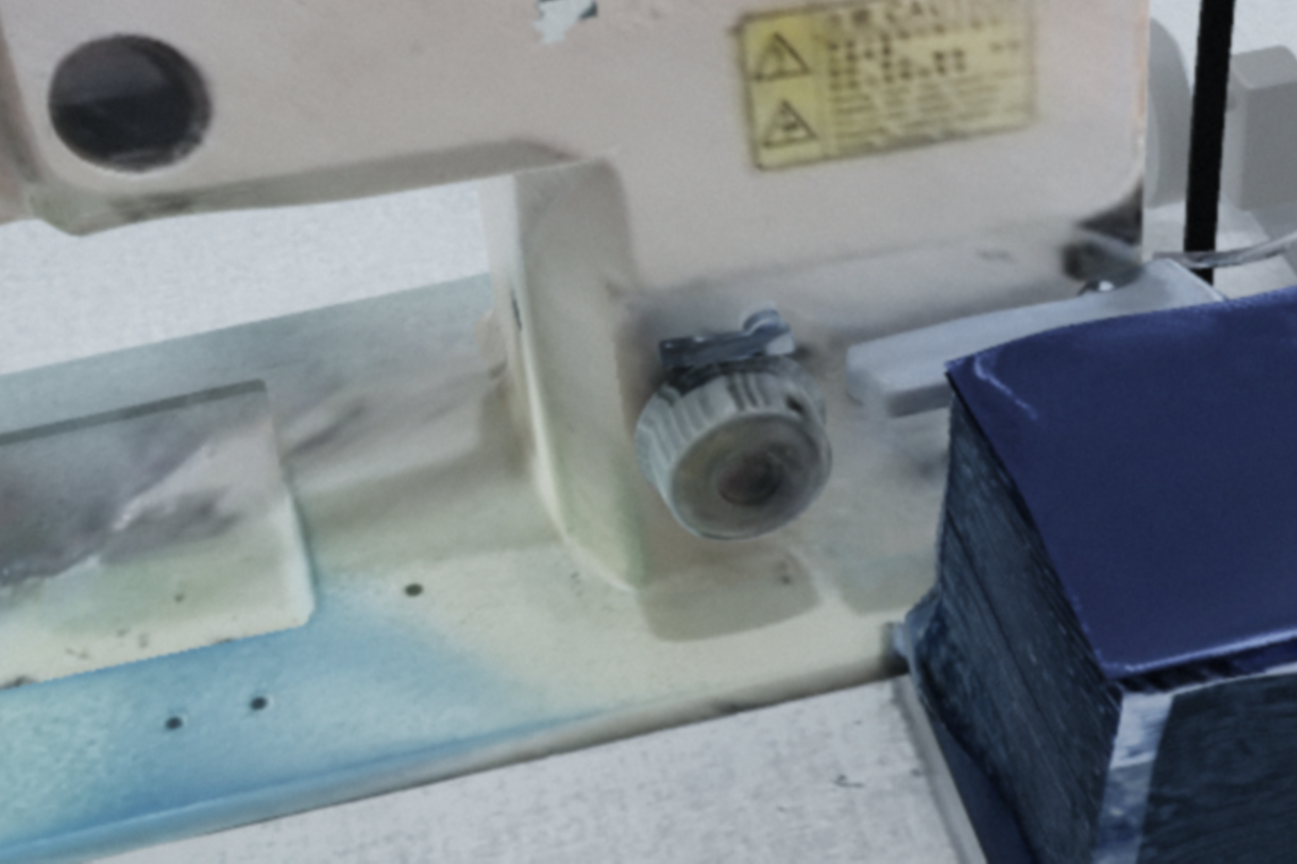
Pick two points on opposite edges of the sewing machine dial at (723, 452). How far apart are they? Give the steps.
Actual size ≈ 4.4 cm
Edges: (637, 463), (827, 439)
Apparent size = √((827 - 637)² + (463 - 439)²) = 192 px
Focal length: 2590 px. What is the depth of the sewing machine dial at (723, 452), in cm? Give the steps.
Distance from the camera = focal length · actual size / apparent size = 2590 · 4.4 / 192 = 59.4 cm
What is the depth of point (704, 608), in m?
0.612
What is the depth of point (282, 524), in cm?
65.6
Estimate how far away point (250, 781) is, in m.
0.582
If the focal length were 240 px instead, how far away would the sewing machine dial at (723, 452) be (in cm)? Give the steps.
Distance from the camera = focal length · actual size / apparent size = 240 · 4.4 / 192 = 5.5 cm
